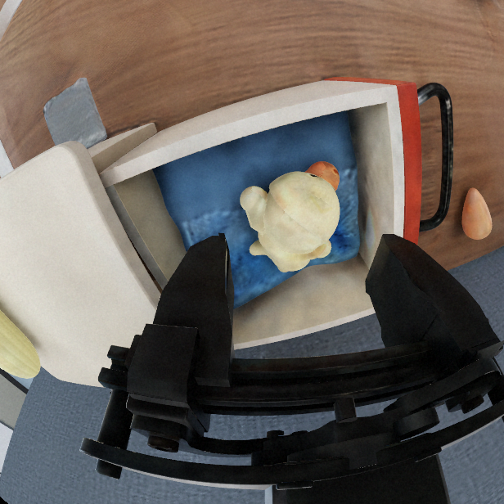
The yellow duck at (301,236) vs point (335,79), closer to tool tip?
yellow duck at (301,236)

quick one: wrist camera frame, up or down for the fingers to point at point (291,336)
down

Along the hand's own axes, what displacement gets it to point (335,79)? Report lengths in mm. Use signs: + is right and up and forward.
28, 60, 82

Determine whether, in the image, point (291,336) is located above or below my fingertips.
below

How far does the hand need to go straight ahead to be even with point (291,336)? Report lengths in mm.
17

